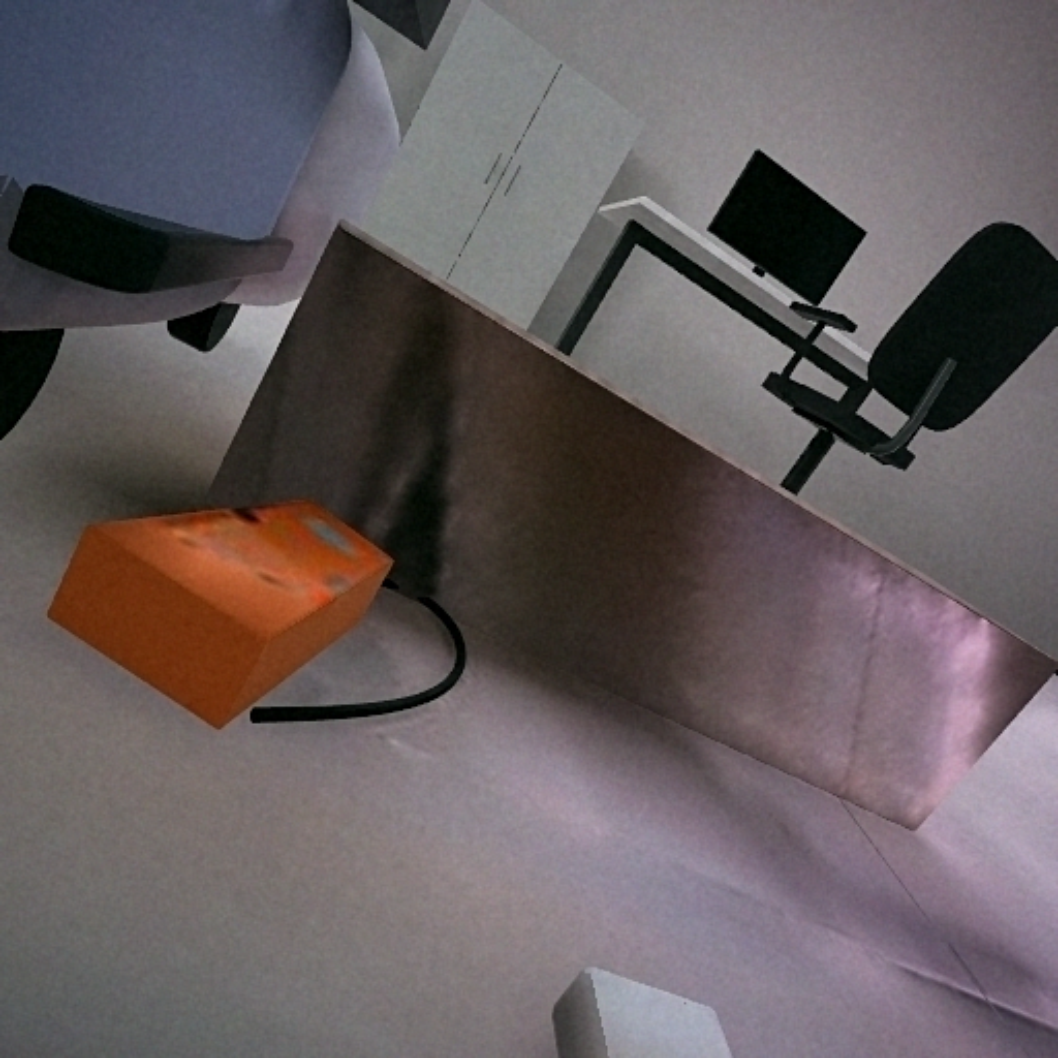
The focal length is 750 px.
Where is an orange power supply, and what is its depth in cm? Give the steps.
Position in the image: (292, 569)
Opposite edges: (122, 520), (320, 651)
Apparent span = √((320 − 122)² + (651 − 520)²) = 237 px
True span ≈ 12.6 cm
Depth = focal length × true span ÷ apparent span = 750 × 12.6 ÷ 237 = 39.9 cm
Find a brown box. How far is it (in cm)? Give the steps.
Position in the image: (577, 579)
Opposite edges: (580, 679), (701, 438)
Apparent span = √((701 − 580)² + (679 − 438)²) = 270 px
True span ≈ 22.1 cm
Depth = focal length × true span ÷ apparent span = 750 × 22.1 ÷ 270 = 61.4 cm
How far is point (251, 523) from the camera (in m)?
0.42
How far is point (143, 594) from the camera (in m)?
0.34
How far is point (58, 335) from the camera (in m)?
0.45
